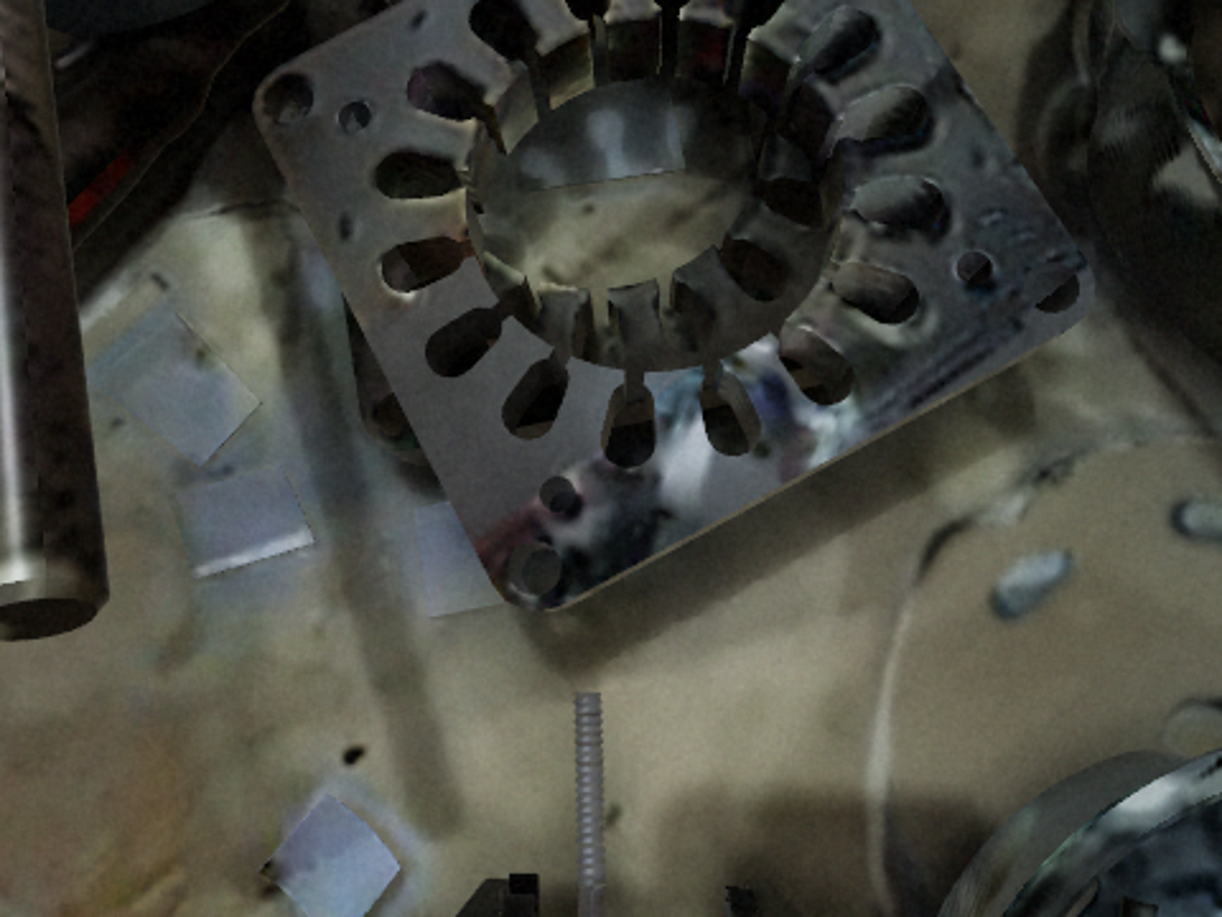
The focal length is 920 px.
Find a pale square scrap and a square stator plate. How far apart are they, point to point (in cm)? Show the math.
Pale square scrap: pixel (309, 867), depth ≈ 11.9 cm
Square stator plate: pixel (426, 62), depth ≈ 11.2 cm
Gap across the image ≈ 10.3 cm
Depth gap = 11.9 − 11.2 = 0.7 cm
Straight-line distance = √(gap across the image² + depth gap²) = √(10.3² + 0.7²) = 10.3 cm
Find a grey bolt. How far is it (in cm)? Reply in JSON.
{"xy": [591, 750], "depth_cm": 11.6}
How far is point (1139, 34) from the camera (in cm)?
10.2
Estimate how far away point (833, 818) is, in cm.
11.6
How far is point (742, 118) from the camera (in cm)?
13.3
